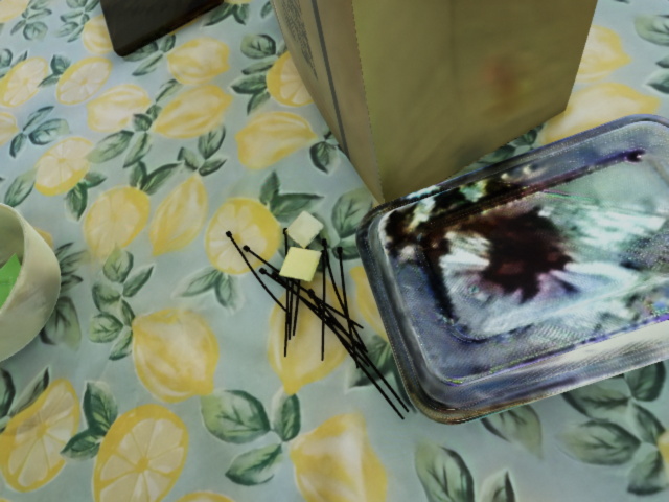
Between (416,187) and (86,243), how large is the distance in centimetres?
31.4

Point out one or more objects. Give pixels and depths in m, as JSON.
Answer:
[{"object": "thin black stick", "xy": [347, 314], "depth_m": 0.334}, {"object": "small pale yellow square", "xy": [296, 269], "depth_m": 0.357}]

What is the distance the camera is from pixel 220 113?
0.471 meters

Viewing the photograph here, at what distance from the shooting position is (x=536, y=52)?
31.7 centimetres

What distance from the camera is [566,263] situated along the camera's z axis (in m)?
0.266

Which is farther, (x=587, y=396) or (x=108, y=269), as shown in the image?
(x=108, y=269)

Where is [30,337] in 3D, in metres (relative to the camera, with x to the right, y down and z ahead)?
(-0.252, 0.071, 0.383)

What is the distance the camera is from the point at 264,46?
0.498 metres

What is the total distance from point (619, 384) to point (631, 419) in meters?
0.021

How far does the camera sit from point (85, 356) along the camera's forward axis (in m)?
0.386

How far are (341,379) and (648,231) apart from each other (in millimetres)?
211

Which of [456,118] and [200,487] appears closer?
[200,487]

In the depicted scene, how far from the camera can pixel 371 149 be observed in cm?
31.1

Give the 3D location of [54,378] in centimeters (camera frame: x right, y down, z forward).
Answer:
(-23.3, 10.6, 38.5)

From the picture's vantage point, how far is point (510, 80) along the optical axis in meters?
0.333

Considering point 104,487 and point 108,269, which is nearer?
point 104,487

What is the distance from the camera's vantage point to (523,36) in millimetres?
306

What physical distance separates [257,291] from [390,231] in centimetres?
12.8
